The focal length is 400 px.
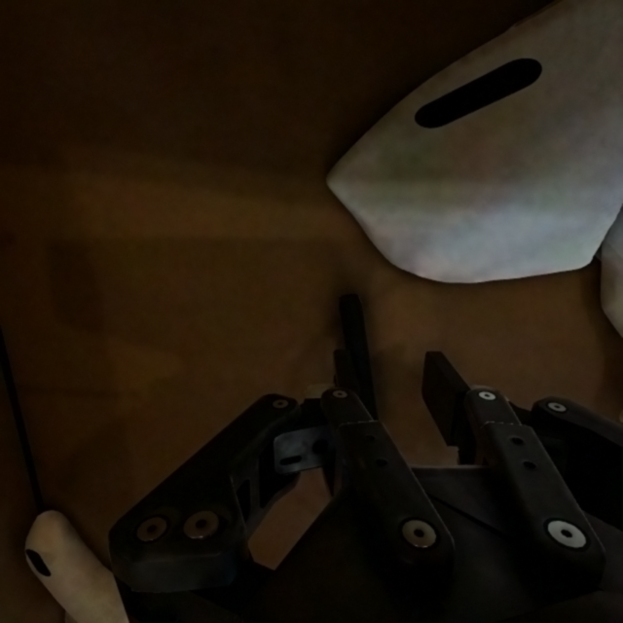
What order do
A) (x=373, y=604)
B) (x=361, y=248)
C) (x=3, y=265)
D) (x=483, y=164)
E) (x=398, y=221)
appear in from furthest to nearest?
(x=3, y=265), (x=361, y=248), (x=398, y=221), (x=483, y=164), (x=373, y=604)

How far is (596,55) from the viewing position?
0.362 ft

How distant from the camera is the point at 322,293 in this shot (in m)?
0.186

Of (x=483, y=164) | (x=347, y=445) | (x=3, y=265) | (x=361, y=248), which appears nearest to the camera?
(x=347, y=445)

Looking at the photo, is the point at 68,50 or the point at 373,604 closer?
the point at 373,604

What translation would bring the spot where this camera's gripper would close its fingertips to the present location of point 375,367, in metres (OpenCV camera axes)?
(0.000, 0.002, 0.029)

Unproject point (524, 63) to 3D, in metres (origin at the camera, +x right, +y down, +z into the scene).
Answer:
(0.064, -0.074, 0.120)

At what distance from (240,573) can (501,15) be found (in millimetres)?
199

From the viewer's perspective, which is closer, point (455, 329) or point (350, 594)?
point (350, 594)

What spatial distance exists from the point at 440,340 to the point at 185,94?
154 millimetres

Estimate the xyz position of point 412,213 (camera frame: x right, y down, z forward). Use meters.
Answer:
(0.039, -0.038, 0.154)

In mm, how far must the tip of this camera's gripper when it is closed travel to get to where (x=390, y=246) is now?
53

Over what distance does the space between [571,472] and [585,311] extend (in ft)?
0.290

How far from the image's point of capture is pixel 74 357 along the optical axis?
0.211 meters

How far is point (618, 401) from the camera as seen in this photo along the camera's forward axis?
193 mm

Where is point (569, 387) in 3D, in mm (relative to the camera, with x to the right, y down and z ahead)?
(125, 37, 194)

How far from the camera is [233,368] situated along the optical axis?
0.201 metres

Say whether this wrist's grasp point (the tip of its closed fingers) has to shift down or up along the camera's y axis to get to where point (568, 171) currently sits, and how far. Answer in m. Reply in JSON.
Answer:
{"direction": "up", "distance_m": 0.069}

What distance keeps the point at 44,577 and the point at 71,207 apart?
0.250 m

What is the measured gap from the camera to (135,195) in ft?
0.565

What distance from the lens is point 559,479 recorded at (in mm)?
82

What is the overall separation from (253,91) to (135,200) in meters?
0.067

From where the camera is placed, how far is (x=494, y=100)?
12.7cm

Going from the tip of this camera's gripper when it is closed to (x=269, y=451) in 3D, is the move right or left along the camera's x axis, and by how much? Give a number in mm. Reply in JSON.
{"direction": "left", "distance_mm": 44}

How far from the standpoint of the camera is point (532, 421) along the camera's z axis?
0.394ft

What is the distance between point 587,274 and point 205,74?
0.181 m

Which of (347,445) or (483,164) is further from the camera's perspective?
(483,164)
